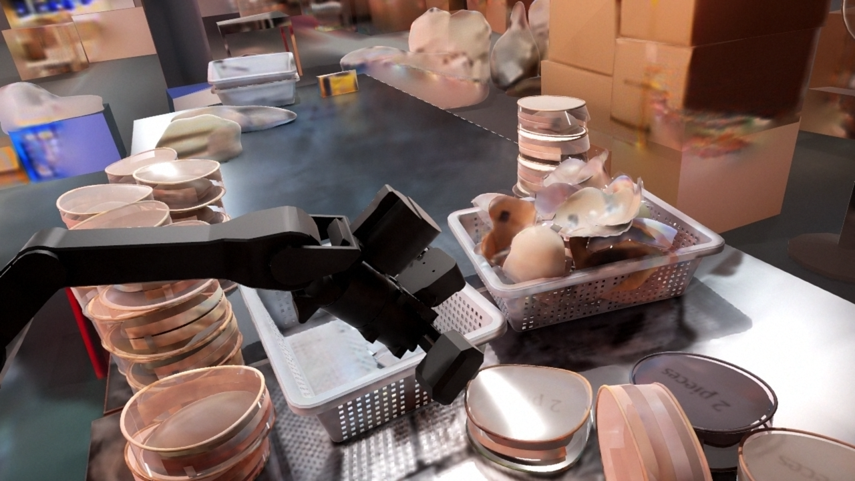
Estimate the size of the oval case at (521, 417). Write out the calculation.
Actual size ≈ 15.5 cm
Opposite edges: (466, 412), (591, 425)
Size in pixels = √((591 - 466)² + (425 - 412)²) = 126 px
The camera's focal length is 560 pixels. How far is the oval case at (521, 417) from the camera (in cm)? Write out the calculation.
Distance from the camera = focal length × actual size / size in pixels = 560 × 15.5 / 126 = 68.9 cm
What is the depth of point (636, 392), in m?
0.63
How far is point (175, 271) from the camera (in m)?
0.46
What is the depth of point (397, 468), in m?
0.72
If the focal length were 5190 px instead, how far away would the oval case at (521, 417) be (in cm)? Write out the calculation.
Distance from the camera = focal length × actual size / size in pixels = 5190 × 15.5 / 126 = 638.5 cm
